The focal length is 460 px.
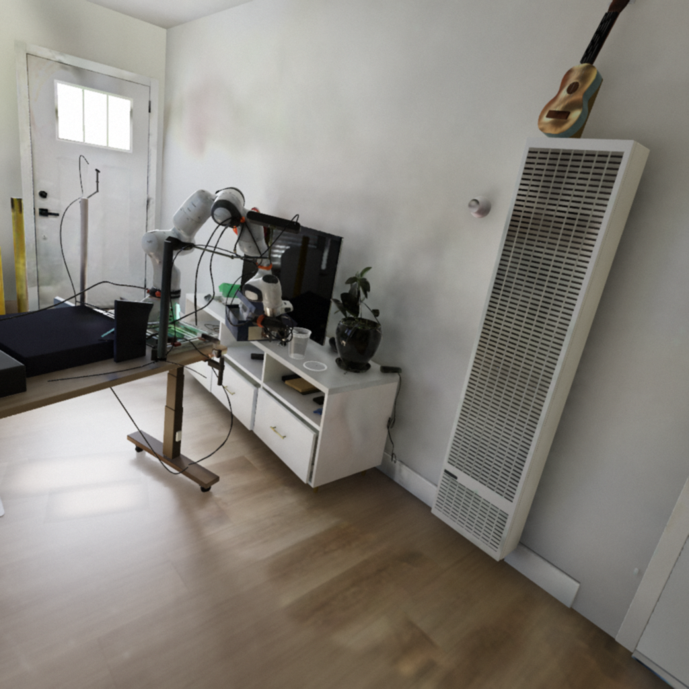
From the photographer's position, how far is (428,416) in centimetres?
233.3

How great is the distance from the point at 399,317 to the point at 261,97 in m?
1.88

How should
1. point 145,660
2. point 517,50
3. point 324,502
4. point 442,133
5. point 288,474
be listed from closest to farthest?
point 145,660 → point 517,50 → point 442,133 → point 324,502 → point 288,474

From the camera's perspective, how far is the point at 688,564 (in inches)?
61.58

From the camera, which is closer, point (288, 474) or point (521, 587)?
point (521, 587)

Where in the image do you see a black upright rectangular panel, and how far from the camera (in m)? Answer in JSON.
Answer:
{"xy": [124, 311], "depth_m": 1.671}

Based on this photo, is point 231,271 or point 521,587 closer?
point 521,587

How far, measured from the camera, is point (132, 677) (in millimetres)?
1366

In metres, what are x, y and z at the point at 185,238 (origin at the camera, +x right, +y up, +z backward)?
(-0.671, 0.447, -1.959)

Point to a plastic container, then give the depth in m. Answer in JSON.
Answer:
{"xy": [294, 344], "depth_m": 2.304}

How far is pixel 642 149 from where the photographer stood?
4.899 ft

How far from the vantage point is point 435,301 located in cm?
223.5

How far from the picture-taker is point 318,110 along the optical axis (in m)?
2.72

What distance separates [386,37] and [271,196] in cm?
122.1

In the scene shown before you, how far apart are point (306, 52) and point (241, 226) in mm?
1535

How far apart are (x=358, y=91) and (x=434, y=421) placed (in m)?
1.77

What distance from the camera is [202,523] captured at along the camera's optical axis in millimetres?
2003

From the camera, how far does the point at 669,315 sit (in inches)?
60.70

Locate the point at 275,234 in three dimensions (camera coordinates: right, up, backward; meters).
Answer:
(-0.411, 0.656, -2.770)

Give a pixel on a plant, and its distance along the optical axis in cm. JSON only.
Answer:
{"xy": [360, 332], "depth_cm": 219.1}
